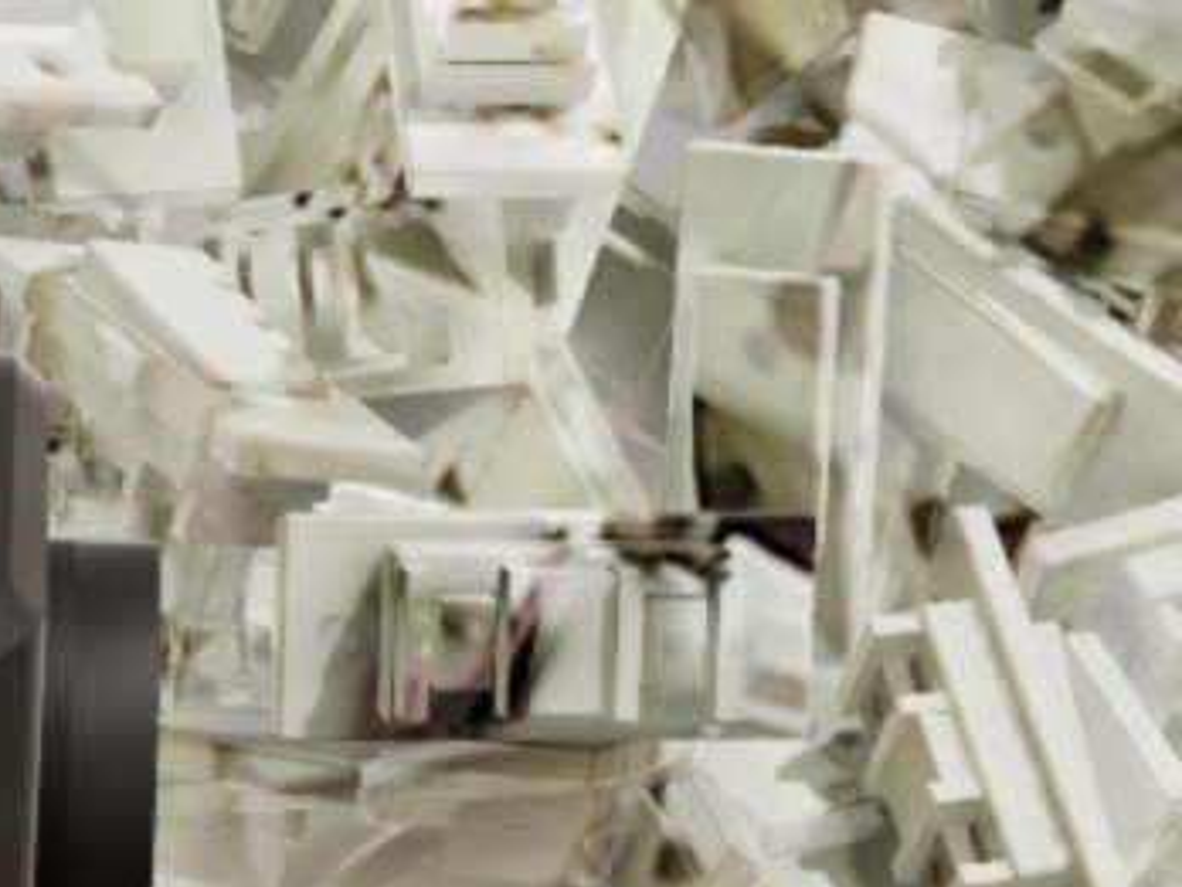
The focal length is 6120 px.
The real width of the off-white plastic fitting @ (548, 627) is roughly 2.4 centimeters.
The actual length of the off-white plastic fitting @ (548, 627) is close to 5.6 centimeters.
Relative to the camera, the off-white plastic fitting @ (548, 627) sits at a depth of 61.2 centimeters.
